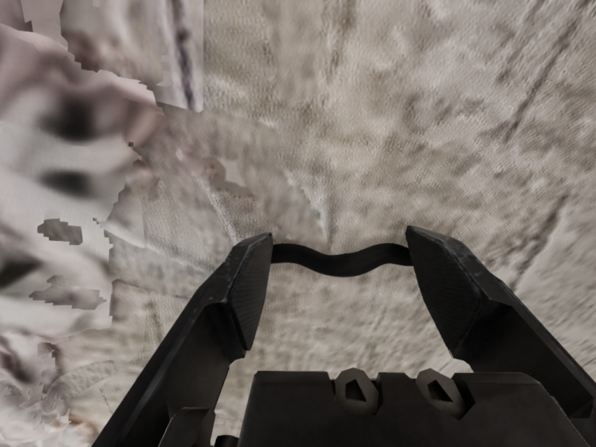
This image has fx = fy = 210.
[INFO] the black strip at (369, 262) range from camera: 4.0 inches
[INFO] less depth (the point at (84, 170) vs the point at (118, 228)): the point at (84, 170)
[INFO] closest to lens, the point at (35, 142) or the point at (24, 262): the point at (35, 142)
[INFO] range to the point at (101, 304): 5.3 inches
[INFO] the point at (70, 151) depth (from camera): 3.3 inches
[INFO] straight-line distance the point at (24, 262) to the black strip at (369, 262): 6.8 inches
[INFO] the point at (376, 262) depth from viewpoint: 4.1 inches
